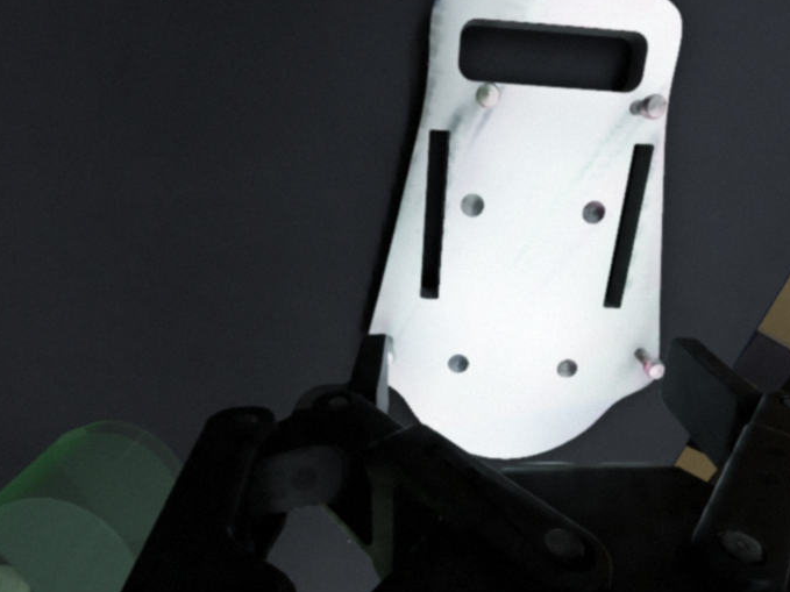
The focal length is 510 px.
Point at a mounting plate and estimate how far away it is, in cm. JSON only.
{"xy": [512, 326], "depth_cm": 31.5}
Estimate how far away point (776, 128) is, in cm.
29.9
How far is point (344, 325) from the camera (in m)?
0.334
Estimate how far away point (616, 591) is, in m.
0.070
